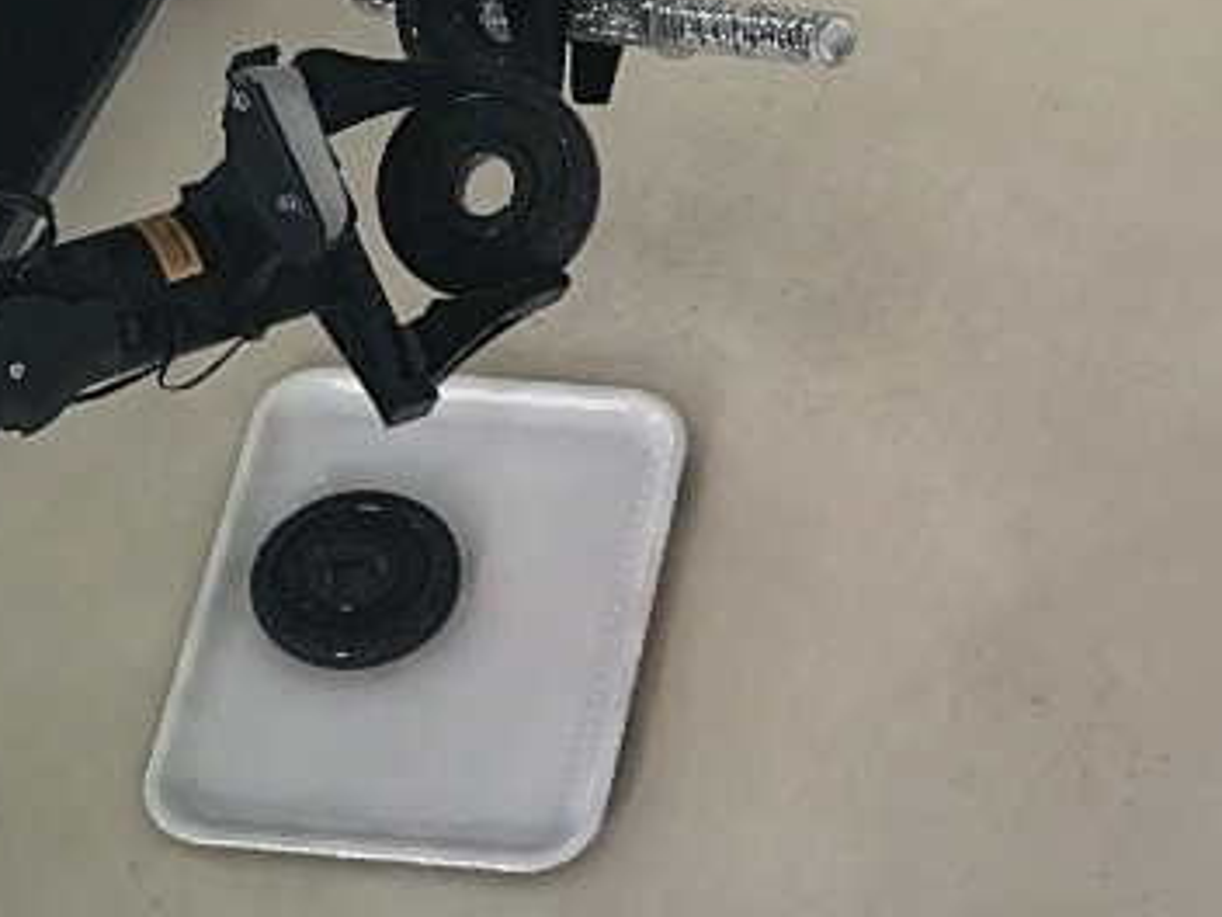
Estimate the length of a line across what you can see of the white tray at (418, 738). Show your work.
Actual size ≈ 20.0 cm
Edges: (208, 569), (638, 666)
Apparent size = √((638 - 208)² + (666 - 569)²) = 441 px
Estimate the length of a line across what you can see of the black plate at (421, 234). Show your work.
Actual size ≈ 9.5 cm
Edges: (378, 212), (596, 148)
Apparent size = √((596 - 378)² + (212 - 148)²) = 227 px
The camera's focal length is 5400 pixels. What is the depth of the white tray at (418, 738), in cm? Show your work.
Depth = focal length × actual size / apparent size = 5400 × 20.0 / 441 = 244.9 cm
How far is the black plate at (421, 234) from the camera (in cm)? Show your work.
Depth = focal length × actual size / apparent size = 5400 × 9.5 / 227 = 226.0 cm
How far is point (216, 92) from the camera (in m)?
2.580
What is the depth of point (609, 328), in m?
2.461
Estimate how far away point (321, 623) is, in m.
2.331
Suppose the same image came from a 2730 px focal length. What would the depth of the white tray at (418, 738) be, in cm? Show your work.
Depth = focal length × actual size / apparent size = 2730 × 20.0 / 441 = 123.8 cm
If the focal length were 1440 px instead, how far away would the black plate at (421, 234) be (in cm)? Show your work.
Depth = focal length × actual size / apparent size = 1440 × 9.5 / 227 = 60.3 cm
